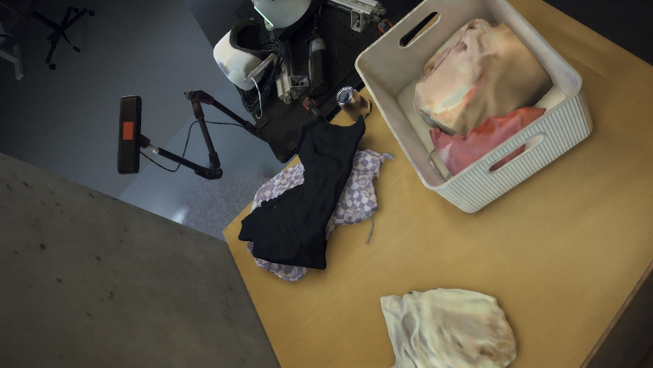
### Please tell me the depth of the peach garment at pixel [473, 69] as seen from the camera. In m, please.
1.008m

### For this image, is the camera closer to the black shirt at pixel [331, 152] or not, when compared with the black cylinder at pixel [317, 47]? Yes or no?
yes

### Camera distance of the white curved shell at pixel [241, 48], in m?
1.381m

### Looking at this photo, what's the depth of pixel [512, 267], in m?
0.923m

### Report the depth value at pixel [127, 127]. In m, please.
1.129m

### What is the direct line distance between pixel [325, 60] and the white curved shell at pixel [241, 48], in m?
0.222m

### Would pixel [252, 22] be farther from the viewpoint than pixel [155, 313]? Yes or no?
yes

